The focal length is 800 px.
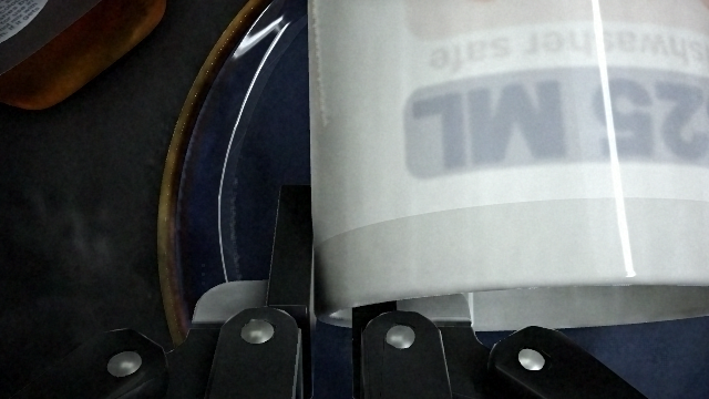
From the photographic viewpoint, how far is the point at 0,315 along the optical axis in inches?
11.83

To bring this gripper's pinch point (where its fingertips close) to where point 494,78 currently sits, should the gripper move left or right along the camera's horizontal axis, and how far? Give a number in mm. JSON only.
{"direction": "right", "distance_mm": 23}

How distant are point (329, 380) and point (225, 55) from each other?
11.5 centimetres

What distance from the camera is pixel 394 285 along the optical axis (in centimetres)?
11.6

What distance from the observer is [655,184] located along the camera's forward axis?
110mm

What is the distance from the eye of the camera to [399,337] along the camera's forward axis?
117mm

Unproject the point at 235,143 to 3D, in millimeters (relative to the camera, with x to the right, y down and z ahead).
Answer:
(-41, -19, 279)

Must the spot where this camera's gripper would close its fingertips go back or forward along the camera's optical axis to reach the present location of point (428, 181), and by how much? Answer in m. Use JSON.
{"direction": "back", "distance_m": 0.046}

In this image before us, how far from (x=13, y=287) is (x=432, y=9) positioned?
237 mm

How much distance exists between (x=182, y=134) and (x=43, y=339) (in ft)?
0.316

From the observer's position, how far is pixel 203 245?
269mm

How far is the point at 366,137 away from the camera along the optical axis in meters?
0.125

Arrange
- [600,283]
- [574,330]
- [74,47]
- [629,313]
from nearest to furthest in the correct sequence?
[600,283] < [629,313] < [574,330] < [74,47]

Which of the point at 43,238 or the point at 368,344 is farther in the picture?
the point at 43,238

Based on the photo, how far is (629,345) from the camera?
0.245 metres

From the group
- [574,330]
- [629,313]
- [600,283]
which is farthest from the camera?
[574,330]

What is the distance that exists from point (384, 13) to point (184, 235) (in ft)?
0.521

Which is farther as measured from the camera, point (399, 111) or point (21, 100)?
point (21, 100)

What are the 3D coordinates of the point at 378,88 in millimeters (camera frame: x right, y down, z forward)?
(4, -17, 125)

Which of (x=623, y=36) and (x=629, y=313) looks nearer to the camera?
(x=623, y=36)

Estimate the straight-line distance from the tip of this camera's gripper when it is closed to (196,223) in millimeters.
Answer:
119

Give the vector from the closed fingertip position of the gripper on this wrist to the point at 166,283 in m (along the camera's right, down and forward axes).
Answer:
(-0.057, 0.021, 0.096)

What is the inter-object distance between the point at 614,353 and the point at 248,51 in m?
0.156

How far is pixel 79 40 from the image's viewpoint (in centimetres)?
29.1

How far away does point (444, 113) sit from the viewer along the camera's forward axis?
0.116 metres

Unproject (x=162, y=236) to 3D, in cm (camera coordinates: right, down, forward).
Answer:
(-6.3, 1.2, 26.2)

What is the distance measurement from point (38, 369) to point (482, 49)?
0.238 metres
